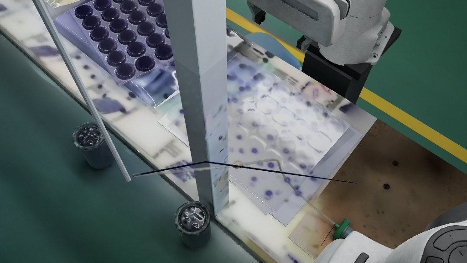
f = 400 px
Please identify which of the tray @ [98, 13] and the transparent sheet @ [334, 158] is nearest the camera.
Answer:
The transparent sheet.
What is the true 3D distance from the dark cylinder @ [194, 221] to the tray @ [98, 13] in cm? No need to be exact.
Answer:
66 centimetres.
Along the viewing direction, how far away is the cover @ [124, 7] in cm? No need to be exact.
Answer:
107 centimetres.
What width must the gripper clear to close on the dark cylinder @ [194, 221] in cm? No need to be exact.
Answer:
6 centimetres.
